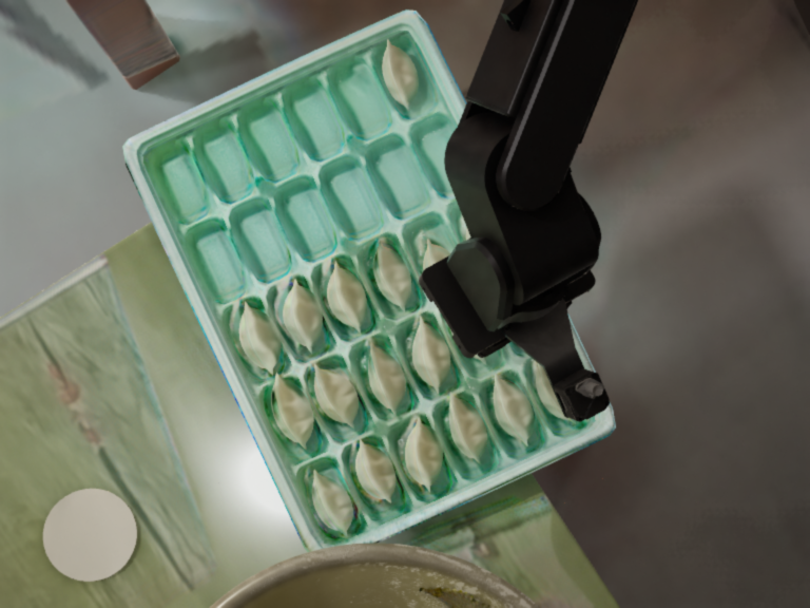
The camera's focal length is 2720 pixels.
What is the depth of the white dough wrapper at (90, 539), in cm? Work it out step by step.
Actual size ~ 6.5 cm
Edges: (90, 488), (90, 581)
Size in the image = 581 - 488 = 93 px
Distance = focal length * actual size / size in the image = 2720 * 6.5 / 93 = 190.1 cm
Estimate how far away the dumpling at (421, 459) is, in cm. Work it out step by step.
Actual size ~ 3.6 cm
Edges: (412, 478), (435, 431)
Size in the image = sqrt((435 - 412)**2 + (478 - 431)**2) = 52 px
Distance = focal length * actual size / size in the image = 2720 * 3.6 / 52 = 188.3 cm
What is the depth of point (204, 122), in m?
1.94
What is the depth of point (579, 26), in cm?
164.8
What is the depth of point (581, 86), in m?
1.66
